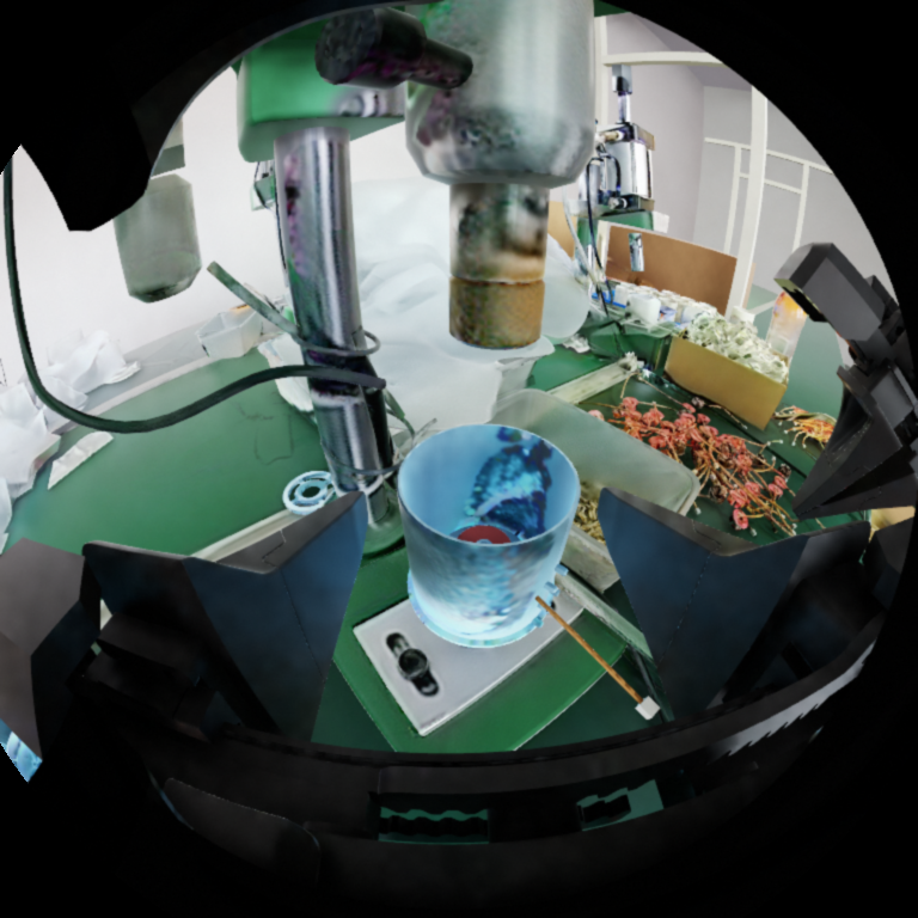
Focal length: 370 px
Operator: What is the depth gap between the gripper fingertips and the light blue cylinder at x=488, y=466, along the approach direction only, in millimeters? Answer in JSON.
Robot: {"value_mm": 21}
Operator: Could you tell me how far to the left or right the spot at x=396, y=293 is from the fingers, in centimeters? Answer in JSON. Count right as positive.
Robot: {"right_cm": -8.3}
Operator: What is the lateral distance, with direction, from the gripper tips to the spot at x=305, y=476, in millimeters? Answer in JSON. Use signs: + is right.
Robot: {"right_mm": -144}
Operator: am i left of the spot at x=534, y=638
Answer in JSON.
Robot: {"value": true}
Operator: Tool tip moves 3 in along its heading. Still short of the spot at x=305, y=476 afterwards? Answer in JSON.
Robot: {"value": true}
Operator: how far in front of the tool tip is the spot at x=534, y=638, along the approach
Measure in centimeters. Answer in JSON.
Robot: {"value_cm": 1.5}
